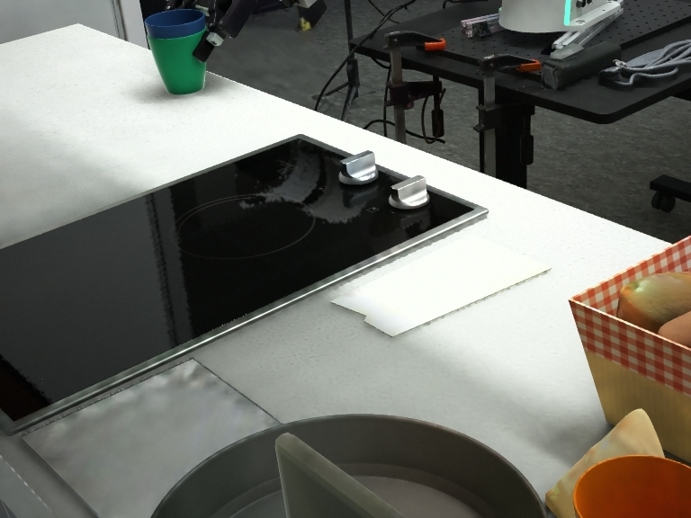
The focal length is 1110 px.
Prompt: When you look at this photo, can you tell me which of the two, the blue cup at pixel (179,22) or the hob knob at pixel (411,191), is positioned farther away from the camera that took it?
Response: blue cup

Prompt: Tell me the distance from the viewpoint to the spot at pixel (292,129). [meters] Number only.
Response: 1.32

Prompt: How far off is the white paper at pixel (479,271) from the blue cup at pixel (179,22) in meters? Number only.
Response: 0.68

Prompt: please estimate depth for the spot at pixel (234,84)
[meters] Number only.
Response: 1.48

Prompt: Which has the larger depth value, the spot at pixel (217,151) or the white paper at pixel (479,271)?
Response: spot at pixel (217,151)

Prompt: From the camera, how far is the tied grey cable at pixel (645,61) in meters? Number only.
Response: 1.81

Prompt: please estimate depth for the green cup at pixel (179,52)
[meters] Number only.
Response: 1.42

